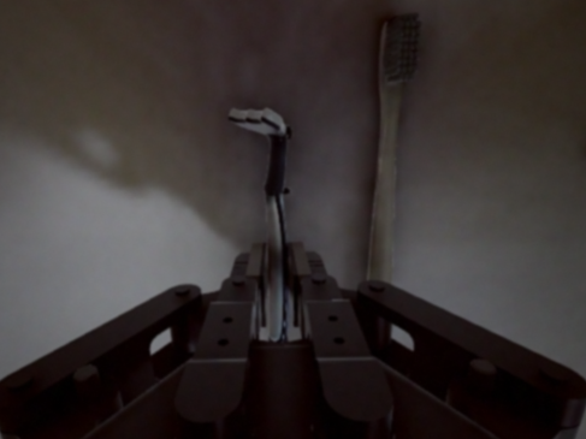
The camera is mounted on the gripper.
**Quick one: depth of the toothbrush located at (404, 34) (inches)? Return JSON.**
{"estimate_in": 5.3}

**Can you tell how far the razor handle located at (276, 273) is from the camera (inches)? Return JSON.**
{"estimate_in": 6.2}

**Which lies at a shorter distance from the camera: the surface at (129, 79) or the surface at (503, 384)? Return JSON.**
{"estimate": "surface at (503, 384)"}

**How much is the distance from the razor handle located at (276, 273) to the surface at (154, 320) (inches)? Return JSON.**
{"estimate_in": 2.7}

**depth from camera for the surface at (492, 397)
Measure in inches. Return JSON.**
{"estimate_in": 3.2}

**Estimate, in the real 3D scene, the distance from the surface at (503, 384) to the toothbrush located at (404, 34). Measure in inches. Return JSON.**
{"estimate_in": 4.7}

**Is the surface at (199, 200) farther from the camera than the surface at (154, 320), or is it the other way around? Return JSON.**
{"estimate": "surface at (199, 200)"}

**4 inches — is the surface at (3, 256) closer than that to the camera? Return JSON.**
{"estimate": false}

